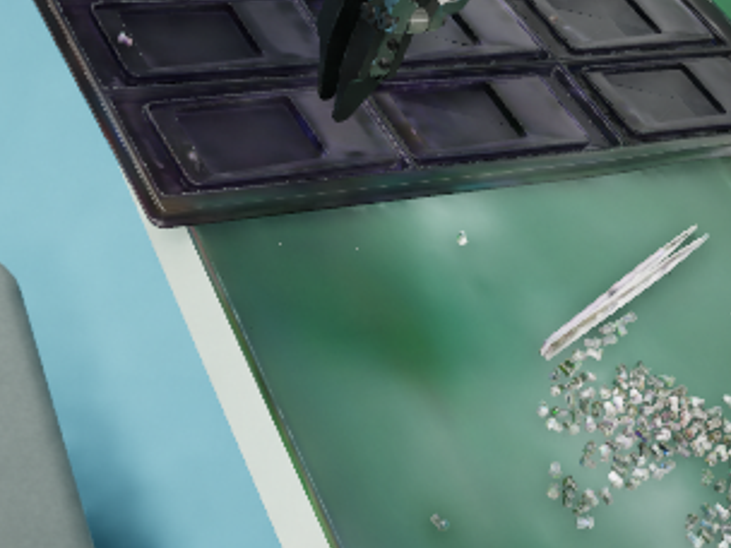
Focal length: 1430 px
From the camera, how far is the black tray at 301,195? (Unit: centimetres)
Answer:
About 62.7 centimeters.
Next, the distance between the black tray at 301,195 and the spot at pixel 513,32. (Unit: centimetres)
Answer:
Roughly 21.1 centimeters in a straight line.
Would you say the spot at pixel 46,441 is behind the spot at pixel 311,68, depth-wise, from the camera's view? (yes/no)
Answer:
Yes.
